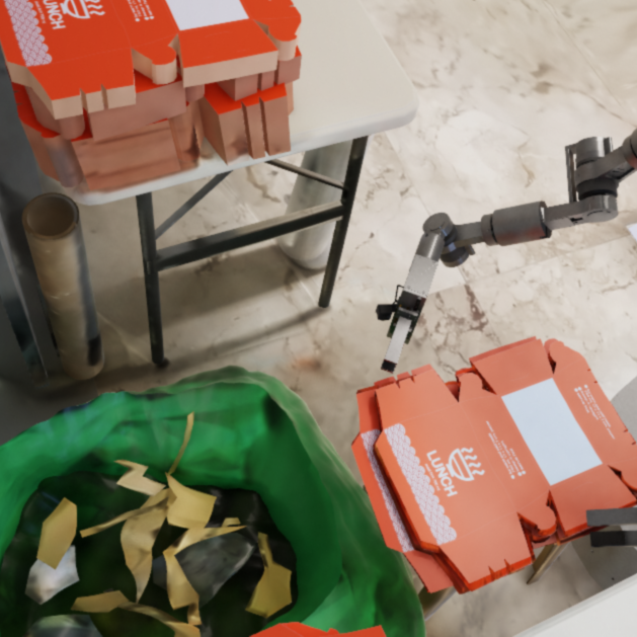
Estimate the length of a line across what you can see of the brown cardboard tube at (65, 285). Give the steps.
Physical span ≈ 9.1 cm
Opposite edges: (41, 291), (90, 281)
Apparent span = √((90 − 41)² + (291 − 281)²) = 50 px
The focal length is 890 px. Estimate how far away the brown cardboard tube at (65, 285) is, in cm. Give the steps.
Distance from the camera = focal length × physical span / apparent span = 890 × 9.1 / 50 = 162.0 cm
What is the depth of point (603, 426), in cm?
152.9
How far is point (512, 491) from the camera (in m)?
1.432
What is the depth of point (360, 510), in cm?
161.2
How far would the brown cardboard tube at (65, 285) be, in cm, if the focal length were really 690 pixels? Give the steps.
Distance from the camera = focal length × physical span / apparent span = 690 × 9.1 / 50 = 125.6 cm
